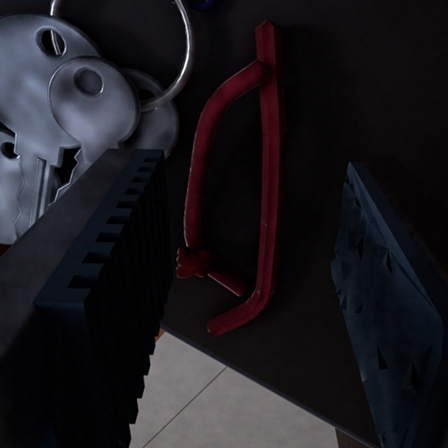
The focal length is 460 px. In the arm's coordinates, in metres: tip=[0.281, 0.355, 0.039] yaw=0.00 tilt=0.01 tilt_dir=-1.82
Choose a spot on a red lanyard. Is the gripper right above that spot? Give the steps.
Red lanyard: at (262, 69)
Going straight down, the gripper lands at: (250, 145)
Error right in the picture ~ 0.002 m
Error up in the picture ~ 0.020 m
Picture right, in the arm's axes = (cos(yaw), sin(yaw)) = (cos(0.00), sin(0.00)) = (1.000, 0.000)
Picture up, in the arm's axes = (-sin(yaw), cos(yaw)) = (0.000, 1.000)
Move = error right * picture right + error up * picture up = 0.002 * (1.000, 0.000) + 0.020 * (0.000, 1.000) = (0.002, 0.020) m
Goal = tip + move = (0.281, 0.355) + (0.002, 0.020) = (0.283, 0.375) m
Length of the move = sqrt(0.002**2 + 0.020**2) = 0.02010 m
Lined up (within 0.02 m)? 0.02010 >= 0.02, so no
